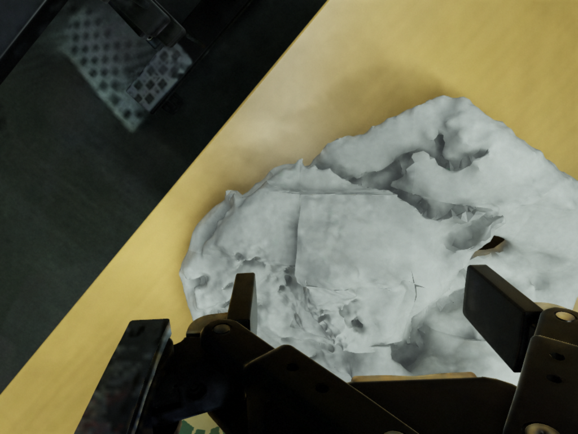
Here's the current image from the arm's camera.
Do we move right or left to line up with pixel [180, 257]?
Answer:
left
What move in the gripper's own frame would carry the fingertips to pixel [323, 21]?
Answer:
left: 0.6 centimetres, up: 11.2 centimetres and forward: 8.8 centimetres
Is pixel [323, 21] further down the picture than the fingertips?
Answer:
no
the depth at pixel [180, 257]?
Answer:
25.9 centimetres
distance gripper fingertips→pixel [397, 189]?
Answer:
6.9 centimetres
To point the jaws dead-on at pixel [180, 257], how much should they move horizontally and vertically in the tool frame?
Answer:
left: 9.3 centimetres and down: 2.5 centimetres
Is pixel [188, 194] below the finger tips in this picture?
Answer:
no
